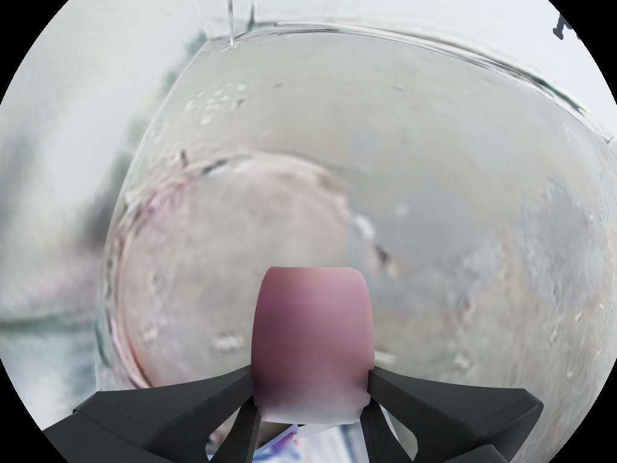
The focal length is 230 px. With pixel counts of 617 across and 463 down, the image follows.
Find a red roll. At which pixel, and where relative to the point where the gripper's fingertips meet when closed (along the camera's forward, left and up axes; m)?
[319,315], offset (-0.009, -0.003, 0.033)

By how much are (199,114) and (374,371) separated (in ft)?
1.063

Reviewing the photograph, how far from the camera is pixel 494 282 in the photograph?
18.1 centimetres

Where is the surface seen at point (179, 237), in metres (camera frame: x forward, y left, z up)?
(0.205, 0.128, -0.006)

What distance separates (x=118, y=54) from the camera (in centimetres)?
15.3

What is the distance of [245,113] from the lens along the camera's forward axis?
24.9cm

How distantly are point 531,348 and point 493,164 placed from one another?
0.236m

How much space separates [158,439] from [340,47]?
43.9 cm

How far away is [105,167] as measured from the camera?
194 mm

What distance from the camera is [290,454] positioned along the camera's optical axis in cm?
13.1

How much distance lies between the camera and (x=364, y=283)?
9.5cm

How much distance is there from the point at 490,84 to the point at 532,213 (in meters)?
0.273

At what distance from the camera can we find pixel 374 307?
0.182 m

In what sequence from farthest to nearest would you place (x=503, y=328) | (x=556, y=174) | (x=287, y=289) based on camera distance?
(x=556, y=174), (x=503, y=328), (x=287, y=289)

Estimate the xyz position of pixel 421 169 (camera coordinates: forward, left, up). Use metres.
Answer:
(0.219, -0.121, 0.067)

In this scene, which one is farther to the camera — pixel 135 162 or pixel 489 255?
pixel 135 162

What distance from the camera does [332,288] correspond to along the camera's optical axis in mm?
90

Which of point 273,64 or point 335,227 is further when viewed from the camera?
point 273,64
